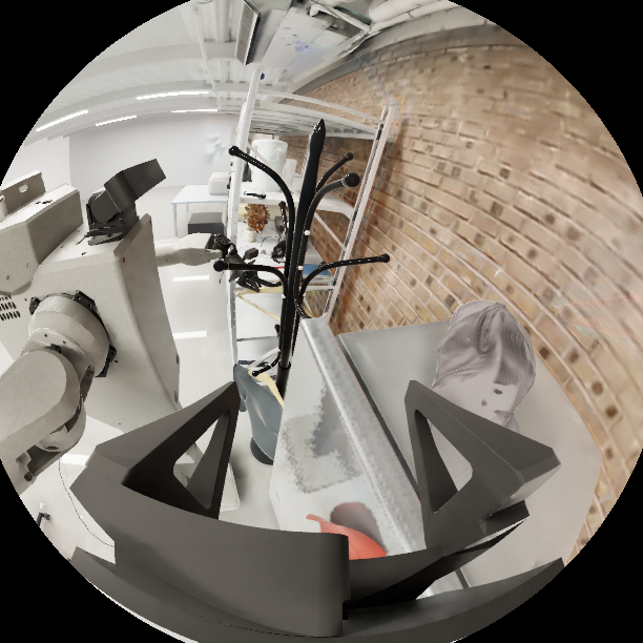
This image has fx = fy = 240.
> depth of the black coat rack located at 304,223
Maybe 0.470 m.
> Tell me the distance between the camera and the metal shelving rack located at 276,120.
Around 1.127 m.
> Is the brown spiky ball located at 260,213 located more distant from the camera compared to the point at 483,248?
Yes.
> Let me know the depth of the point at 144,296.
It's about 0.325 m away.
> Of the point at 313,374 and the point at 353,125, which has the smaller depth?
Closer: the point at 313,374
> What distance separates the black coat rack located at 304,223 from the metal shelving rack located at 276,120?
Somewhere around 1.286 m.
> Guess how far the point at 58,341 is from the lens.
I'd say 0.179 m.
